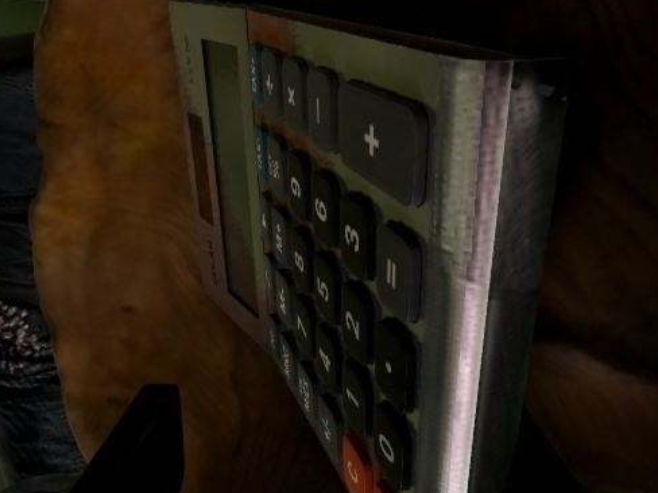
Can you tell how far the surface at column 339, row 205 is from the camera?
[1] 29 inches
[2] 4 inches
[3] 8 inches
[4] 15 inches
2
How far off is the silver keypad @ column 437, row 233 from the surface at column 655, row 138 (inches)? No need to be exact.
1 inch.
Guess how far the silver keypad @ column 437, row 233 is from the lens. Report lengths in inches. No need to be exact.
3 inches.
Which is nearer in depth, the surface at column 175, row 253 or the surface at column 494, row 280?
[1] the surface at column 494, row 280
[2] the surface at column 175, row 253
1
